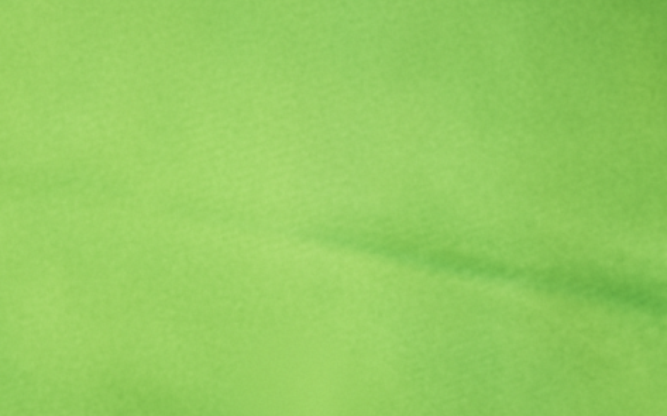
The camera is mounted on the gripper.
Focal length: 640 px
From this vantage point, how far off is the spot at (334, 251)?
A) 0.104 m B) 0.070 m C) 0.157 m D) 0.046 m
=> C
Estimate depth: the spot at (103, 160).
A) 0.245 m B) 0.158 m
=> B
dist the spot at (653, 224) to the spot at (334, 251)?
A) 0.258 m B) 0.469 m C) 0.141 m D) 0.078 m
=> D
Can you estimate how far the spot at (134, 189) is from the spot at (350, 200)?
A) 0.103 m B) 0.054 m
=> B
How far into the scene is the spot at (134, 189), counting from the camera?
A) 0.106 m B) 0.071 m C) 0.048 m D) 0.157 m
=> D
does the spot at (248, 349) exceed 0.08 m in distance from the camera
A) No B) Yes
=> B
